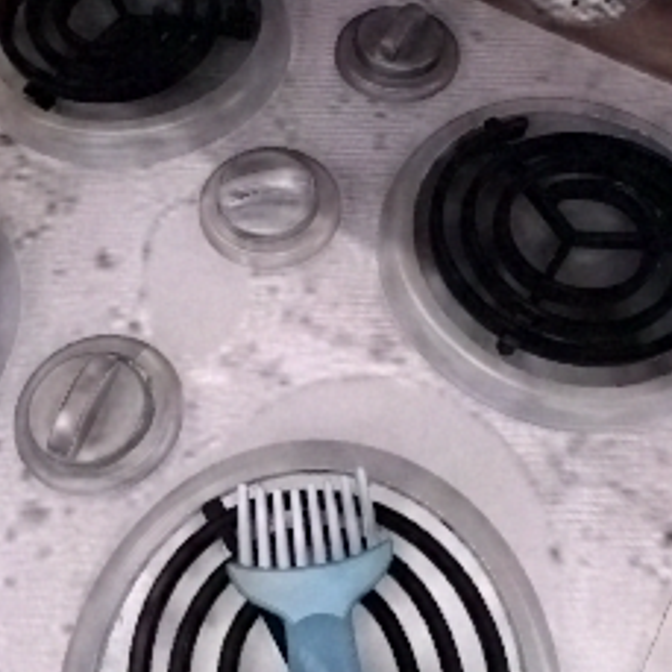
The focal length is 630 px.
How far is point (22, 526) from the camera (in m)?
0.190
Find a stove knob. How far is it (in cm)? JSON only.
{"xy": [406, 57], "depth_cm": 25.6}
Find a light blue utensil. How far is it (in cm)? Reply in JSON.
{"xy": [327, 641], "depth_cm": 14.5}
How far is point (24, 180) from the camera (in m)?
0.243
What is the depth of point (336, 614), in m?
0.150
